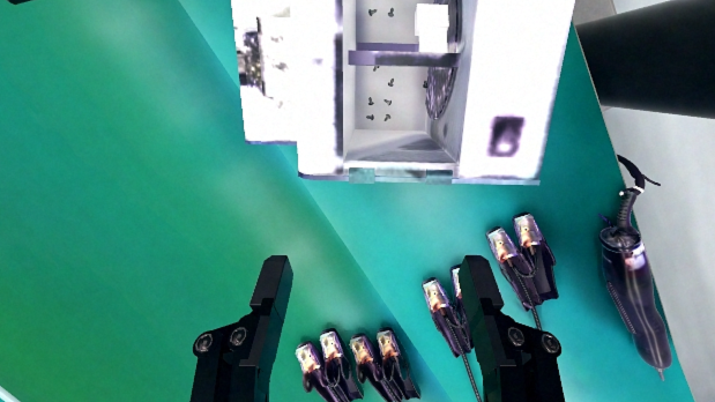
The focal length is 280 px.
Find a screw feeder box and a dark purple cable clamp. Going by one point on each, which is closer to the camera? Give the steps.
Screw feeder box: at (481, 44), depth ~ 11.8 cm
Dark purple cable clamp: at (317, 367), depth ~ 36.1 cm
Depths: 11.8 < 36.1
Answer: screw feeder box
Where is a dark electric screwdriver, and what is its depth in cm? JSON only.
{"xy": [641, 309], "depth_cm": 30.8}
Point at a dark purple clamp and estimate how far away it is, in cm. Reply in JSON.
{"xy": [535, 288], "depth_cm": 31.7}
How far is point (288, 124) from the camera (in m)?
0.196
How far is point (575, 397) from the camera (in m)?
0.390
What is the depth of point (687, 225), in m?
1.159
